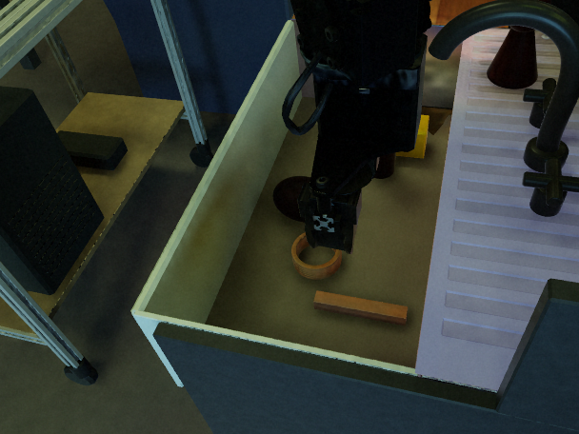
Input: Out of the light wooden stick at (354, 308) and the spot at pixel (127, 286), which is closer in?
Output: the light wooden stick at (354, 308)
Input: What's the distance to the wooden ring at (310, 274) from the camera position? (in cm)
Output: 41.9 cm
Input: Is the spot at pixel (106, 398) less than 55 cm out from the lens? Yes or no?
Output: no
Input: I want the depth gap: how far behind the spot at pixel (254, 136) is the spot at pixel (50, 399)? (in cm)
Output: 40.8 cm
Input: Find which of the spot at pixel (6, 20) and the spot at pixel (107, 122) lies farther from the camera.
Output: the spot at pixel (107, 122)
